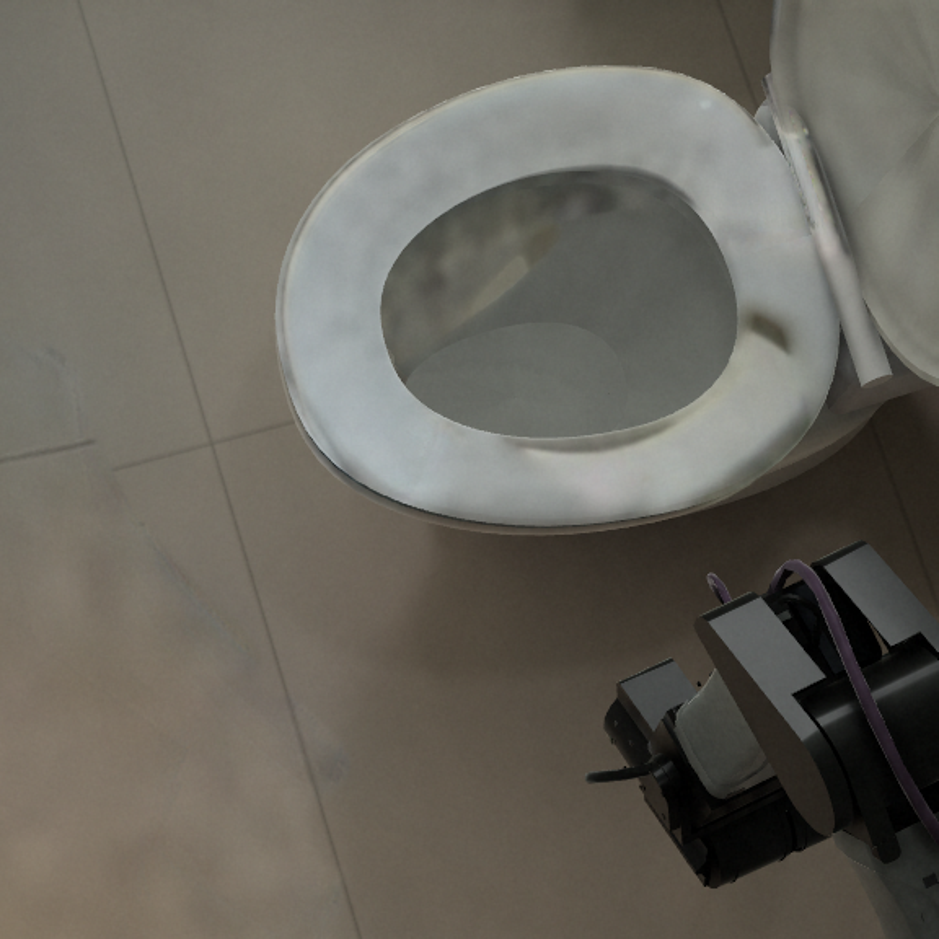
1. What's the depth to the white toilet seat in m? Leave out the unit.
2.18
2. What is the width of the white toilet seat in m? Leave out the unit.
0.43
